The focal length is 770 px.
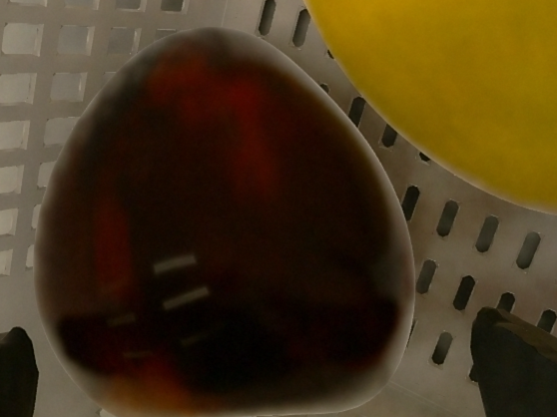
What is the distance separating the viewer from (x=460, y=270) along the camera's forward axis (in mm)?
186

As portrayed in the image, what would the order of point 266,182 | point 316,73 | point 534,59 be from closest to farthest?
point 534,59 → point 266,182 → point 316,73

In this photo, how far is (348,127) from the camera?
150 millimetres

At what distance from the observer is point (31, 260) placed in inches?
9.93

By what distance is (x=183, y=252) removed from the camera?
12.7 cm

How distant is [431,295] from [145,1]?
0.10 m

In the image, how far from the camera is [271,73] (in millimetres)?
146

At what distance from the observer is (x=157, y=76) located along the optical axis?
0.472 ft

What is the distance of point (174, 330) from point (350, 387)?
0.113 feet

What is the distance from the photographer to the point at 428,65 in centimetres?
11.6

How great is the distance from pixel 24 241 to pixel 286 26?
81 mm

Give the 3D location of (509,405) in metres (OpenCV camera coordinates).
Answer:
(0.038, 0.032, 0.129)

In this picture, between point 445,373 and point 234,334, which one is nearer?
point 234,334

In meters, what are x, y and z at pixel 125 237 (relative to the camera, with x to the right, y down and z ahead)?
(-0.026, 0.005, 0.130)

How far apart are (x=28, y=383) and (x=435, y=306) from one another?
0.321 feet

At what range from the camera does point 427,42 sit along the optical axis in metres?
0.11

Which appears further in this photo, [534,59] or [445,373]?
[445,373]
